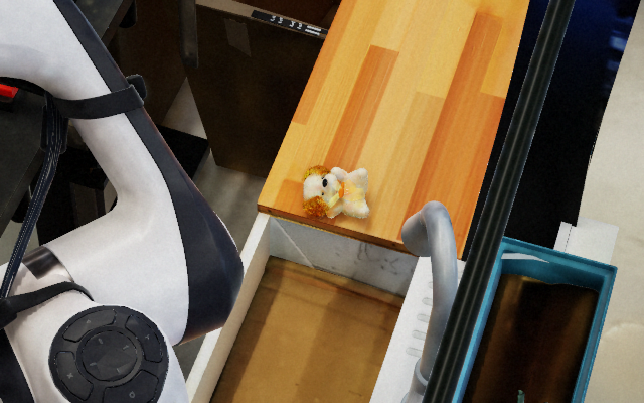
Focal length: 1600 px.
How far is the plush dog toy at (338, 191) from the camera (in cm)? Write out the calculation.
Real size ≈ 5.9 cm
Edge pixels: (303, 191), (366, 192)
Apparent size = √((366 − 303)² + (192 − 191)²) = 63 px
Depth = focal length × real size / apparent size = 1600 × 5.9 / 63 = 149.8 cm
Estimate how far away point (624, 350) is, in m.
2.099
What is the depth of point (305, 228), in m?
1.510
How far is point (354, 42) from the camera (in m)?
1.625
